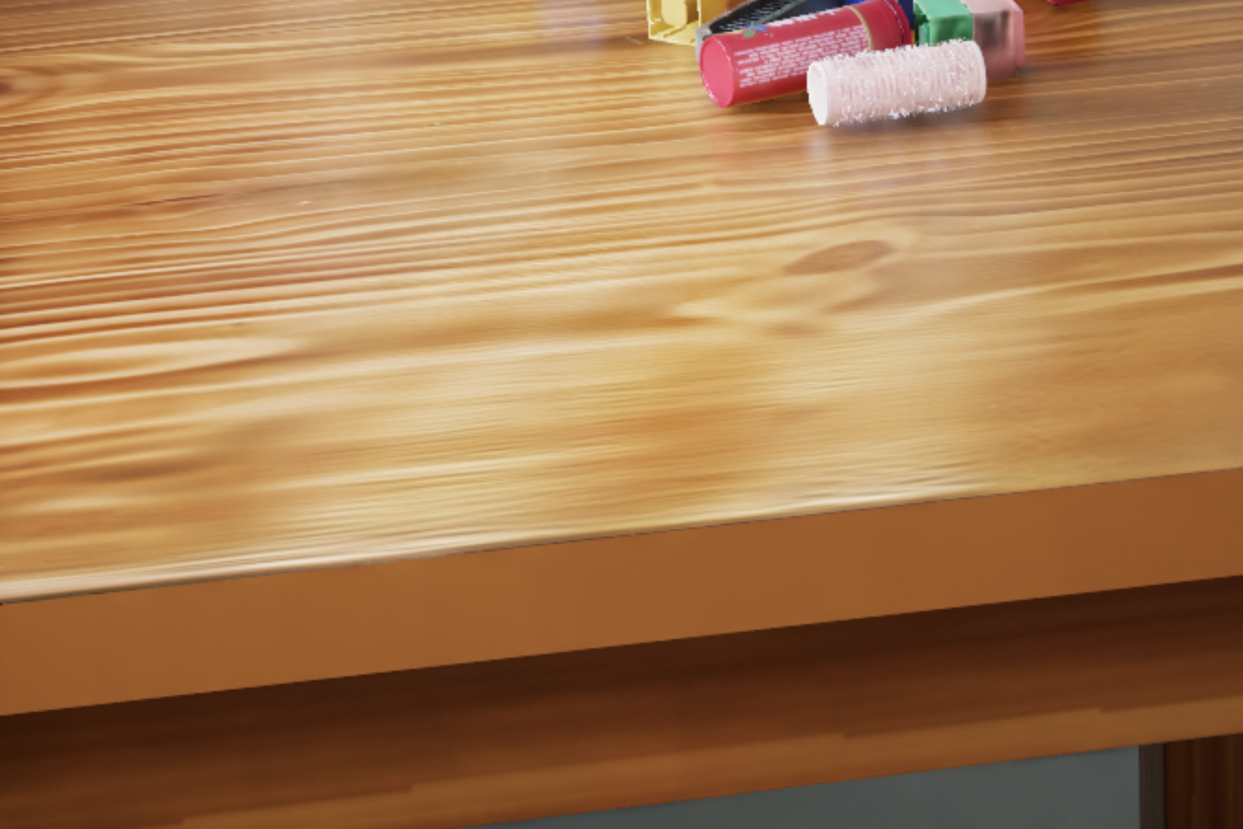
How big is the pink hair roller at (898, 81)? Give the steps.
Real span ≈ 7.6 cm
Edge pixels: (808, 94), (985, 69)
Span in pixels = √((985 - 808)² + (94 - 69)²) = 179 px
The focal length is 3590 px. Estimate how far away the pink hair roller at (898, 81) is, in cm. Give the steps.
Depth = focal length · real span / span in pixels = 3590 · 7.6 / 179 = 152.4 cm
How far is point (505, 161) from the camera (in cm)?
151.1
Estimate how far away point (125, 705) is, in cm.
122.9
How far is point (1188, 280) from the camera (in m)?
1.342
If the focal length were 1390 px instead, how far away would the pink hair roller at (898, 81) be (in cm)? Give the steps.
Depth = focal length · real span / span in pixels = 1390 · 7.6 / 179 = 59.0 cm
